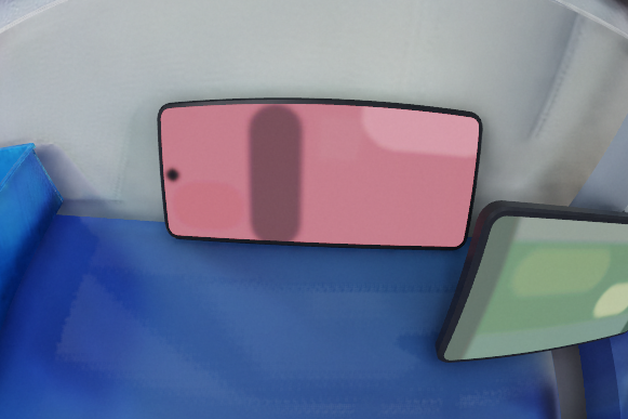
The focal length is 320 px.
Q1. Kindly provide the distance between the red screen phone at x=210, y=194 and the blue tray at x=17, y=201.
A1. 137mm

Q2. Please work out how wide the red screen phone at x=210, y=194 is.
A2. 74mm

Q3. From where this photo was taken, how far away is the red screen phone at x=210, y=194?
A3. 159mm

